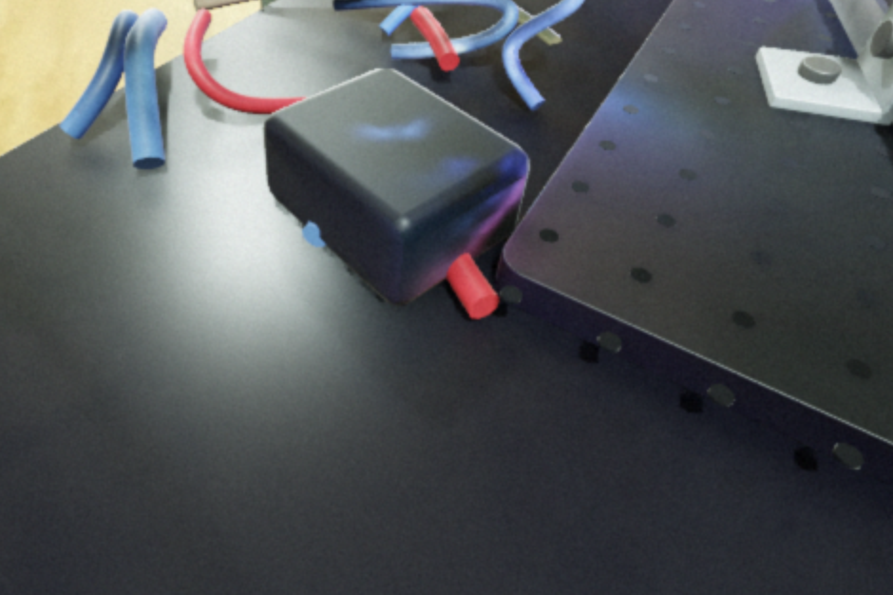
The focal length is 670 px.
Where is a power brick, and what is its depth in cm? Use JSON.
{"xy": [379, 181], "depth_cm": 16.6}
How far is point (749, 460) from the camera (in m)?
0.148
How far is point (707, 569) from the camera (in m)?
0.131
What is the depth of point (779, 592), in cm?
12.9
